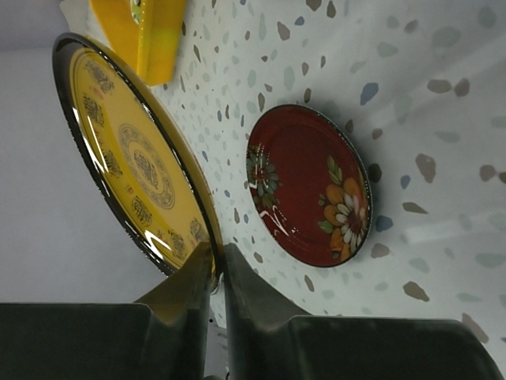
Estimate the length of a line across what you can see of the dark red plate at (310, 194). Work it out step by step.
True size ≈ 15.5 cm
Edges: (277, 105), (340, 264)
Size in the image = √((340 − 277)² + (264 − 105)²) = 171 px
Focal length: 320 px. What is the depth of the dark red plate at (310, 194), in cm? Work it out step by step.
Distance = focal length × true size ÷ size in the image = 320 × 15.5 ÷ 171 = 29.0 cm
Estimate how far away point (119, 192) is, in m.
0.237
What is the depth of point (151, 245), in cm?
23.1
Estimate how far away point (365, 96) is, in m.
0.237
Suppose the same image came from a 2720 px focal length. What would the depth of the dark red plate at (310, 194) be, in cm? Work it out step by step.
Distance = focal length × true size ÷ size in the image = 2720 × 15.5 ÷ 171 = 246.5 cm
